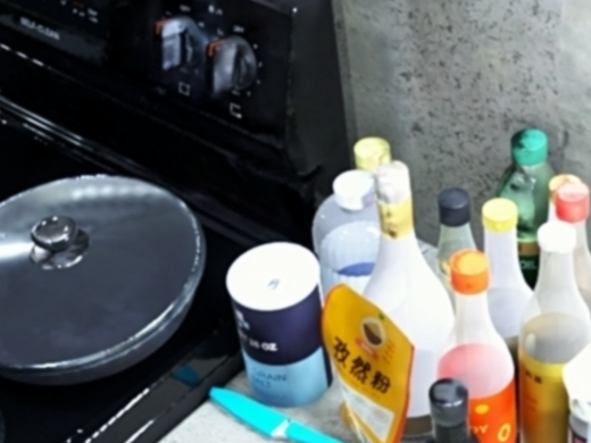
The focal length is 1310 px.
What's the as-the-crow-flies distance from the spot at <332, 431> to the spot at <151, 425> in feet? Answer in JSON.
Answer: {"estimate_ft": 0.6}
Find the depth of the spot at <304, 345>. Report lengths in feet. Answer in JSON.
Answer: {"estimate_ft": 4.0}
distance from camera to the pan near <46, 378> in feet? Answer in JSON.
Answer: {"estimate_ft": 4.0}
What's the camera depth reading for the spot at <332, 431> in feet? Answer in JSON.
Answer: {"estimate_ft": 4.1}
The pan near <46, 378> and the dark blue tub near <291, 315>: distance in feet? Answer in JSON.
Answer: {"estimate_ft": 0.8}
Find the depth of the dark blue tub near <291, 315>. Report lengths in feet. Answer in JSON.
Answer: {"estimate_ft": 3.9}
